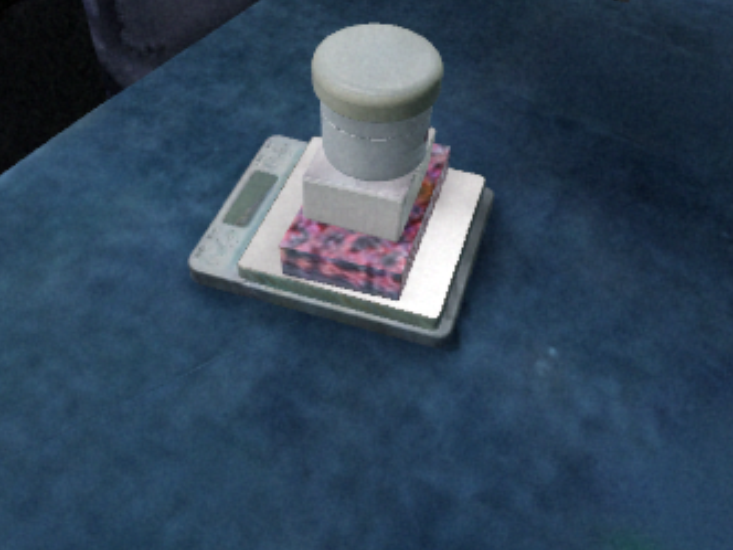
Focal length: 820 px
Which is farther away in this picture, the surface at (692, 118) or the surface at (9, 328)?
1. the surface at (9, 328)
2. the surface at (692, 118)
2
What's the distance from my viewpoint to the digital scale at (241, 237)?
1. 77.7 cm
2. 22.0 cm
3. 41.3 cm
4. 145.9 cm
3
depth check: the pink patterned box at (385, 261) vs the surface at (511, 51), which is farther
1. the pink patterned box at (385, 261)
2. the surface at (511, 51)
2
the camera and the white jar at (376, 146) more than 80 cm apart?
1. Yes
2. No
2
What's the distance from my viewpoint to the surface at (480, 244)?
1. 92.4 cm
2. 42.3 cm
3. 62.5 cm
2
The white block at (341, 193) — depth?
1. 67.1 cm
2. 36.4 cm
2
Depth estimate for the surface at (663, 431), please.
1. 35.9 cm
2. 21.6 cm
1
Who's closer to the camera, the surface at (725, 7) or the surface at (378, 374)?
1. the surface at (378, 374)
2. the surface at (725, 7)
1
